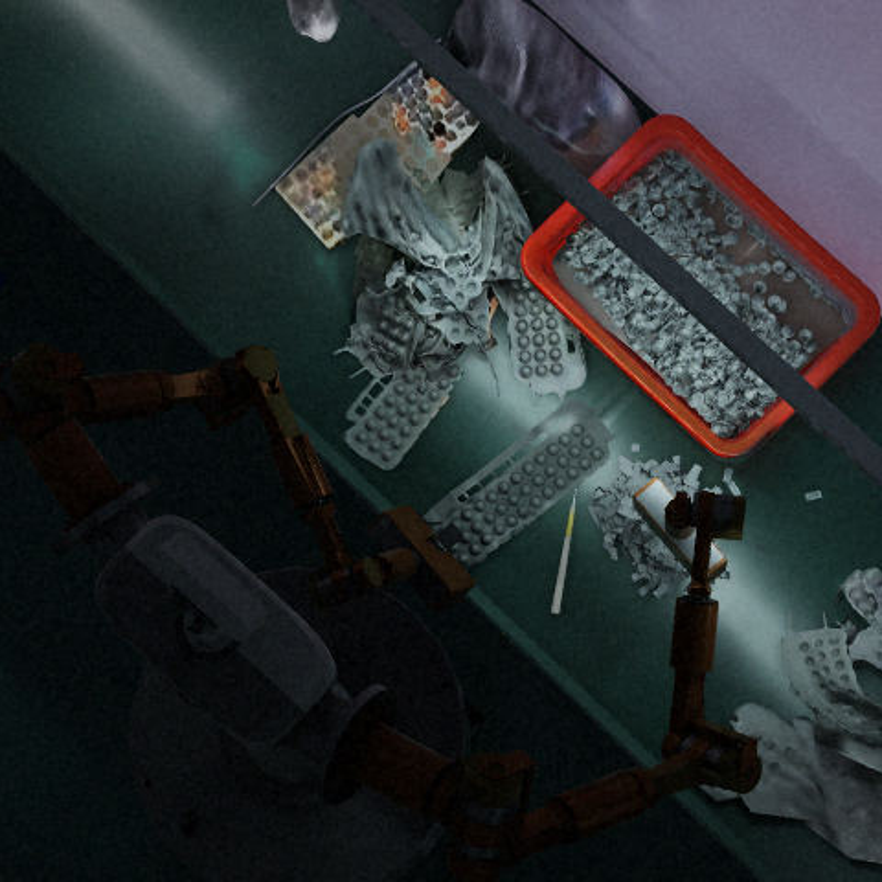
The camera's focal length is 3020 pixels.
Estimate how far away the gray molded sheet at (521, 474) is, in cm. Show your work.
Real span ~ 10.8 cm
Endpoints: (503, 450), (547, 506)
Span in pixels = sqrt((547 - 503)**2 + (506 - 450)**2) = 71 px
Depth = focal length * real span / span in pixels = 3020 * 10.8 / 71 = 459.4 cm
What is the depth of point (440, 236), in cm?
448.6
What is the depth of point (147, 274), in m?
4.600
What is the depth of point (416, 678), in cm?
483.8
